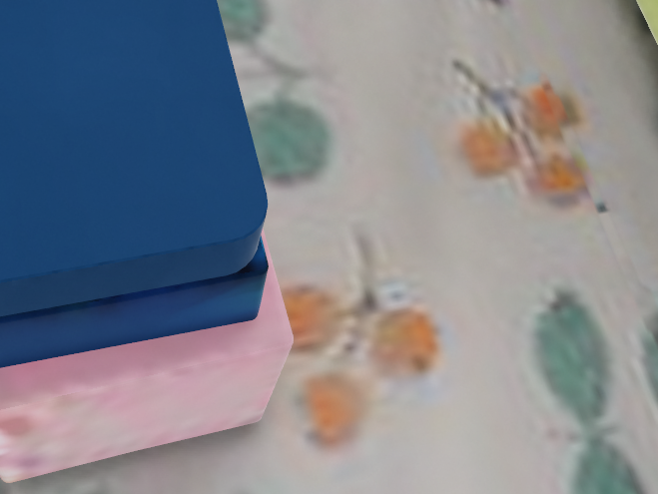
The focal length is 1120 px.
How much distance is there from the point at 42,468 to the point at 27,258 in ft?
0.351

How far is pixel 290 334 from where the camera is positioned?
0.248m

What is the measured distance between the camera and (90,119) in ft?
0.682

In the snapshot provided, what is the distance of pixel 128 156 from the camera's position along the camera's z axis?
0.676 feet

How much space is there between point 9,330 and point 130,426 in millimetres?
65

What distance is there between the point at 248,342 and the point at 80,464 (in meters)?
0.077

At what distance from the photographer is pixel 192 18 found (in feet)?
0.722

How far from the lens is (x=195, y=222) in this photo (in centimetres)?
20.3

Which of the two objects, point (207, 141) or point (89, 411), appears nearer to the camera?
point (207, 141)

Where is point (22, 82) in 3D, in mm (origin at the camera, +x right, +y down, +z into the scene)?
(-58, -31, 209)

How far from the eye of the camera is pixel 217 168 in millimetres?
208

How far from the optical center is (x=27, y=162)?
0.202 meters

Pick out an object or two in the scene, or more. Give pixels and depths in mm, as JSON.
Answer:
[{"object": "dark blue block", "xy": [88, 133], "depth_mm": 207}, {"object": "pink cube", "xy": [166, 376], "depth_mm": 241}]

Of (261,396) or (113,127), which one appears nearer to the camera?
(113,127)

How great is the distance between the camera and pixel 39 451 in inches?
10.58

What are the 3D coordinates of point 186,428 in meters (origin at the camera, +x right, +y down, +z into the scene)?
(-0.037, 0.046, 0.291)

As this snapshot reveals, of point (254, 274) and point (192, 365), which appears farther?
point (192, 365)
